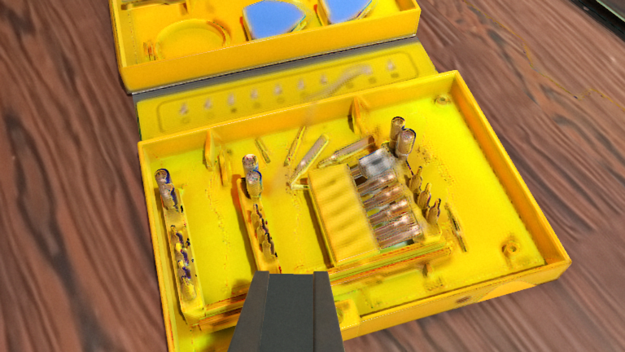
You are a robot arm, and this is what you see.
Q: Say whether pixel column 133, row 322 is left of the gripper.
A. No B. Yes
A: B
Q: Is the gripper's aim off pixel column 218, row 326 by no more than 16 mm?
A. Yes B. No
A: B
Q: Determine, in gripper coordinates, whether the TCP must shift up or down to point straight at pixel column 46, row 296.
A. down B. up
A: A
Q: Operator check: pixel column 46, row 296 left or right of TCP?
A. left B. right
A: A
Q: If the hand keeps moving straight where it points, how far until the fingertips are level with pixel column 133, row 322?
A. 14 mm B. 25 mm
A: B
